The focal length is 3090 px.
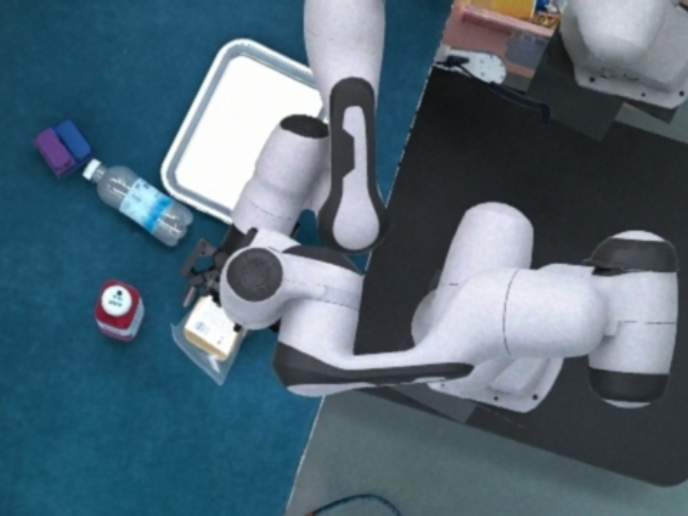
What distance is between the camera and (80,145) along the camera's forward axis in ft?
14.614

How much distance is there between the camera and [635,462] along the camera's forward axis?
5059 mm

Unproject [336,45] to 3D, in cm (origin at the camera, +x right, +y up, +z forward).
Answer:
(-1.1, 28.7, 416.2)

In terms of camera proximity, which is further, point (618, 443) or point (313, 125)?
point (618, 443)

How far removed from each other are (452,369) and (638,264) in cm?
26.4

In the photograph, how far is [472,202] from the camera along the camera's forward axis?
5120mm

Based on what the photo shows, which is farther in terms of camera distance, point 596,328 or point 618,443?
point 618,443

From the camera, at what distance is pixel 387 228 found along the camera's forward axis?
4.254 metres

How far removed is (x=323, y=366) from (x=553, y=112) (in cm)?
111.9

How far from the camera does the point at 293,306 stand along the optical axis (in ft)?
12.748

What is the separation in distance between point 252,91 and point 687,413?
1.025 meters

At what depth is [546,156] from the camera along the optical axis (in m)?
5.137

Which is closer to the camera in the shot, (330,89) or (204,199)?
(330,89)

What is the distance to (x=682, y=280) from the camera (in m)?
5.112

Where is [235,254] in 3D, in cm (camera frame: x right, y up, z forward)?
(-13.5, 0.4, 386.2)

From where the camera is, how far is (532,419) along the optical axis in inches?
199.38

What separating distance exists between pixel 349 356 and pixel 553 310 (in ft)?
0.911
